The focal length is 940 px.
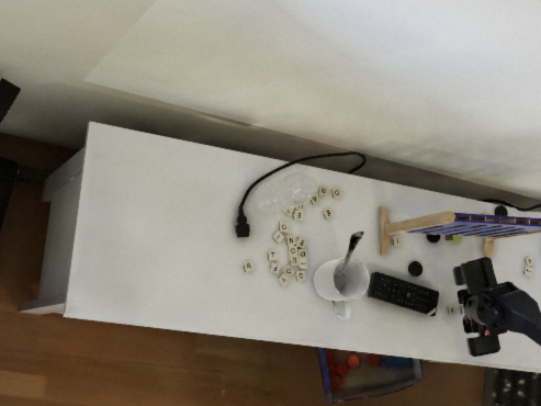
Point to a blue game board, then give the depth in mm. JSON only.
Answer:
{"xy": [482, 224], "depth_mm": 1796}

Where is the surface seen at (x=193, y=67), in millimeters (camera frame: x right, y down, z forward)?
(-133, -235, 1635)

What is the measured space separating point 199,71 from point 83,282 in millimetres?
433

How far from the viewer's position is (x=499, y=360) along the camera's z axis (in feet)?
6.70

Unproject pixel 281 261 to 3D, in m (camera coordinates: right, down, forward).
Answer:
(0.022, 0.117, 1.864)

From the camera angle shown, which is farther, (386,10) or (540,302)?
(540,302)

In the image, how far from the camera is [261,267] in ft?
6.05

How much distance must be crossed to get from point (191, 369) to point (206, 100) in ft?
2.83

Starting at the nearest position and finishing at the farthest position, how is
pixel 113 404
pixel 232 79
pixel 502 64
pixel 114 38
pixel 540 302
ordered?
pixel 502 64 < pixel 114 38 < pixel 232 79 < pixel 540 302 < pixel 113 404

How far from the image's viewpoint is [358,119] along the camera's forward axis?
1795mm

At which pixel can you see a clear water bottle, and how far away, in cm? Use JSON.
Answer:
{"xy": [289, 184], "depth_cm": 172.0}

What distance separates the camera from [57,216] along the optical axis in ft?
6.83

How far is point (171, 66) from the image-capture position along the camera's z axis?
1645 millimetres

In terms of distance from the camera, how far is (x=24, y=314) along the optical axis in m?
2.25

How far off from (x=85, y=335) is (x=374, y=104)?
1.01 m

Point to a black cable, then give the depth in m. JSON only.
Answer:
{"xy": [243, 229], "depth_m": 1.817}

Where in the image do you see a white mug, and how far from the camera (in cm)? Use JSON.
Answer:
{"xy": [325, 285], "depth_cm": 182.4}

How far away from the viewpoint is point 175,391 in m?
2.37

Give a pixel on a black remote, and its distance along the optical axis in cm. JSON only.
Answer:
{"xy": [406, 297], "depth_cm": 194.0}

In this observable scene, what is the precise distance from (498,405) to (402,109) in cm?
138.8

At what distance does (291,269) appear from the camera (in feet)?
6.12

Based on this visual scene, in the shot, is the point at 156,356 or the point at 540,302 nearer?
the point at 540,302
